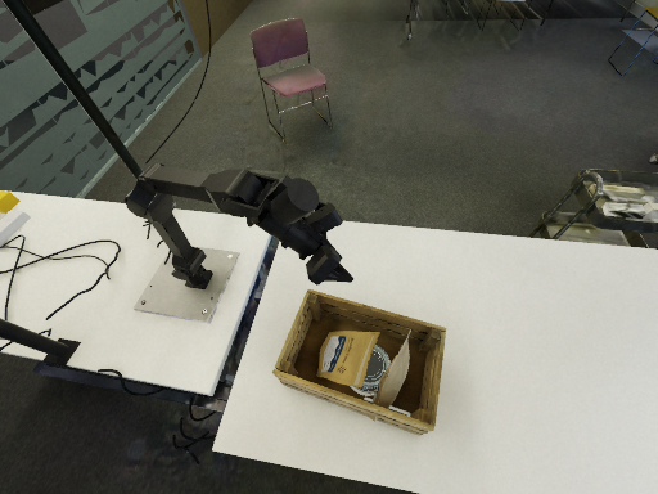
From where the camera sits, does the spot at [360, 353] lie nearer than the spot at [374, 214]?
yes
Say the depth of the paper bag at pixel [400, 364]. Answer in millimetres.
630 millimeters
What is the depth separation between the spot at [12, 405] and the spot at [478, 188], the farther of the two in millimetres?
749 millimeters
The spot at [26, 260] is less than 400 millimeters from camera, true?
no
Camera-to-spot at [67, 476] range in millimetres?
1253 millimeters
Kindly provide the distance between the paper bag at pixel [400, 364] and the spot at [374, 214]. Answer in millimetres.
1534 millimeters
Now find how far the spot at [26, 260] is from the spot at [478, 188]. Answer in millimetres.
2528 millimeters
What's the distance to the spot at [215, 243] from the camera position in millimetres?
1018 millimeters
